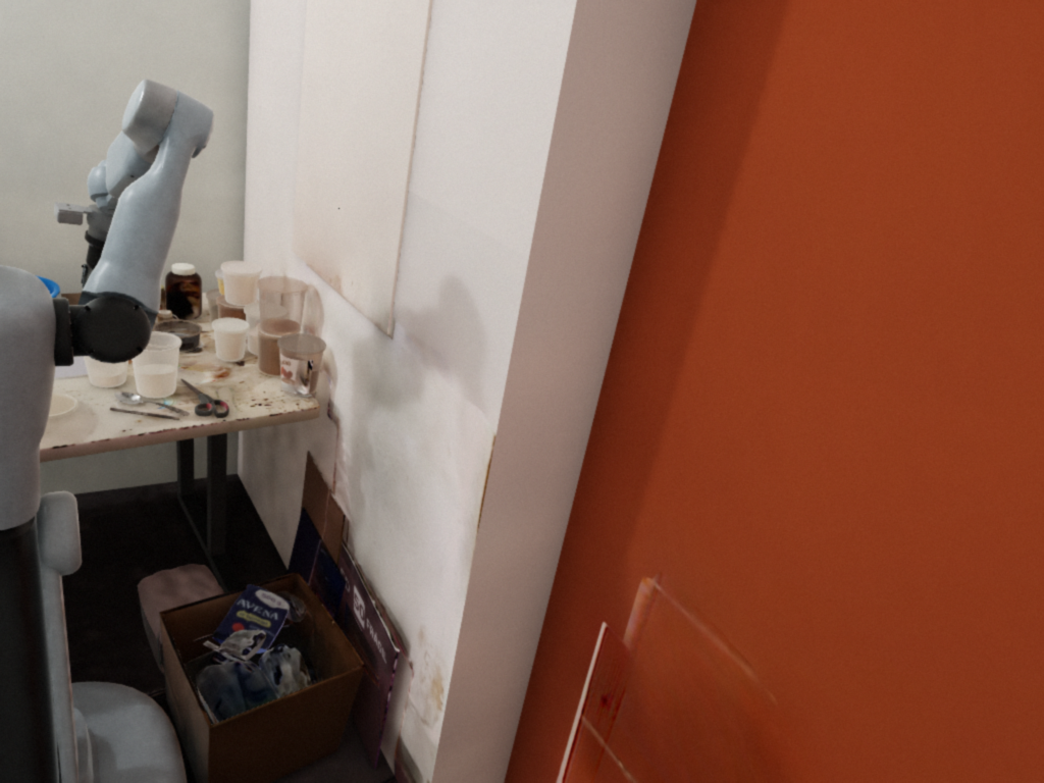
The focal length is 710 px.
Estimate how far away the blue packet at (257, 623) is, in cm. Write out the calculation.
True span: about 13.9 cm
Opposite edges: (231, 607), (276, 636)
Span in pixels = sqrt((276 - 231)^2 + (636 - 607)^2) = 54 px
Distance from the camera = focal length * true span / span in pixels = 710 * 13.9 / 54 = 182.8 cm
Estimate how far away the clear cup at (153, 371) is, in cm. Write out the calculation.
True span: about 16.0 cm
Opposite edges: (151, 397), (158, 331)
Span in pixels = sqrt((158 - 151)^2 + (397 - 331)^2) = 66 px
Distance from the camera = focal length * true span / span in pixels = 710 * 16.0 / 66 = 172.1 cm
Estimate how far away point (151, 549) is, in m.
2.301
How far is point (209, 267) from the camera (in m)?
2.343
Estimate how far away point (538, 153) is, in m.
1.060
